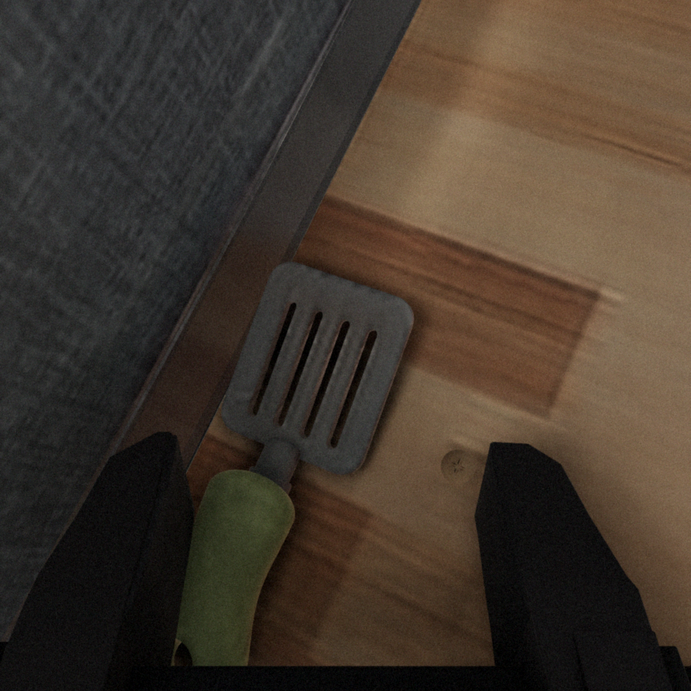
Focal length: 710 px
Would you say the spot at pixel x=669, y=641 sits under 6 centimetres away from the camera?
nope
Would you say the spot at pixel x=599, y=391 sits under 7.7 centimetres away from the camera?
nope
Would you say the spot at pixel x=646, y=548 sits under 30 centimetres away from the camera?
yep
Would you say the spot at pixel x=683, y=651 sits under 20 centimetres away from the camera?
yep
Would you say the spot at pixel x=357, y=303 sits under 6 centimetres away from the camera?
nope
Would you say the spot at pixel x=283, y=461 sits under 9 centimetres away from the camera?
nope
